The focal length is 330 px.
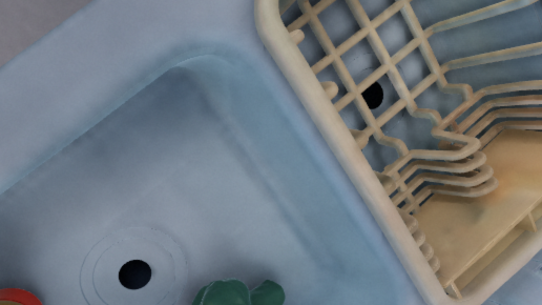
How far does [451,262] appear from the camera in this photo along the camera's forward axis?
0.580 feet

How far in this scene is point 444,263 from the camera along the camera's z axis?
178mm

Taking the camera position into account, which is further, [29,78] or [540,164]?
[540,164]

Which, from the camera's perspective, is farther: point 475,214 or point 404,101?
point 404,101

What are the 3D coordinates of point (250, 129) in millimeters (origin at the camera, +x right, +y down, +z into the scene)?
(-12, -11, 169)

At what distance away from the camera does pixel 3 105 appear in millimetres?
96

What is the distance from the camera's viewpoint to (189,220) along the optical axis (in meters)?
0.18

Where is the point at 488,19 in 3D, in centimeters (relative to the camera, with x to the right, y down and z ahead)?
(11.3, -7.0, 19.9)

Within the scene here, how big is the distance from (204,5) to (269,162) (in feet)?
0.29

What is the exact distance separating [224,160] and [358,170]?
7.5cm

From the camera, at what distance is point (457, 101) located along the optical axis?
0.785ft

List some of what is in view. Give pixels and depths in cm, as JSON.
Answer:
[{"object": "yellow dish rack", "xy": [474, 225], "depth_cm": 18.7}]

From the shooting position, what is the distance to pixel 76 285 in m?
0.16

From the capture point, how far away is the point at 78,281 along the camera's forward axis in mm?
159

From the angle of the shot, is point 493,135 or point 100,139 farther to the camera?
point 493,135

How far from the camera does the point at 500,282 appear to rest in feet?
0.58
